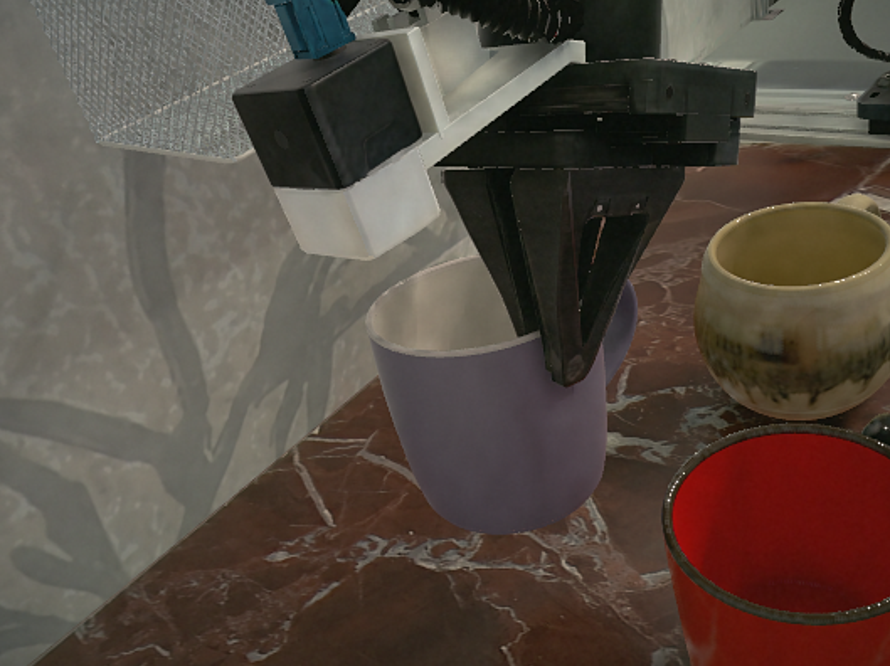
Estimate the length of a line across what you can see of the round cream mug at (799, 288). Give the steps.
Physical size ~ 11.4 cm
Edge pixels: (787, 203), (818, 418)
Size in the image = sqrt((818 - 787)**2 + (418 - 203)**2) = 217 px
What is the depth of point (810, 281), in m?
0.472
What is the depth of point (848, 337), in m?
0.386
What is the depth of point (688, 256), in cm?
59.9
